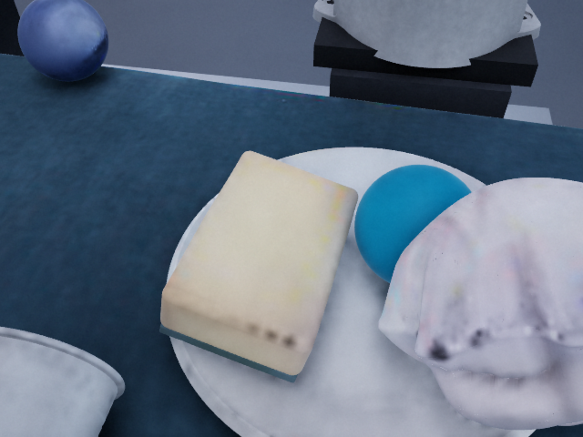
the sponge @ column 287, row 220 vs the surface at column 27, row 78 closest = sponge @ column 287, row 220
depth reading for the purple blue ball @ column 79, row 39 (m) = 0.40
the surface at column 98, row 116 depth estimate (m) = 0.41
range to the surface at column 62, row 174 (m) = 0.37
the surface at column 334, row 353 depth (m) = 0.28
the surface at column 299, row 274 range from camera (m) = 0.26
